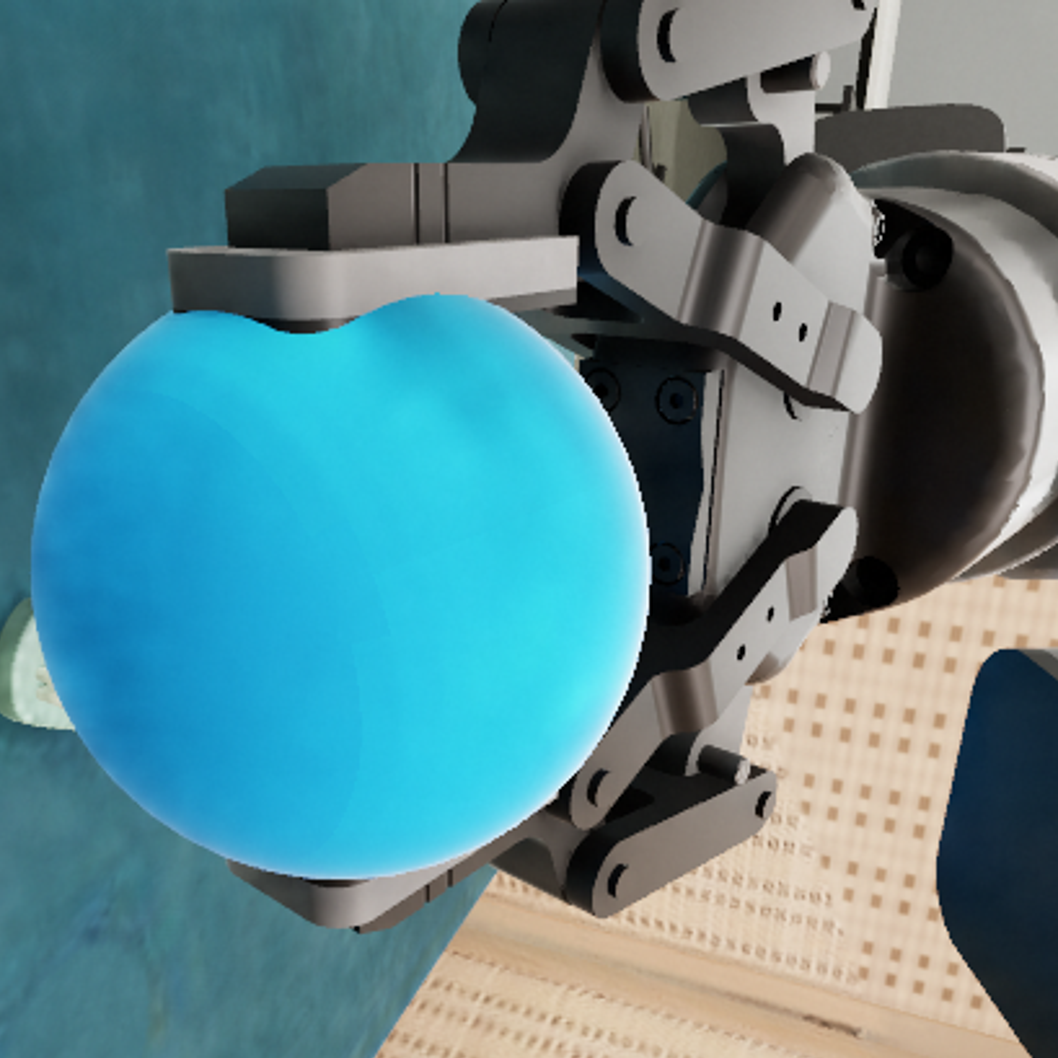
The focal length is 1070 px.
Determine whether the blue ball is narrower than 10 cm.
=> yes
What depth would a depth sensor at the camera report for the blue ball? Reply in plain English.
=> I'd estimate 8.4 cm.
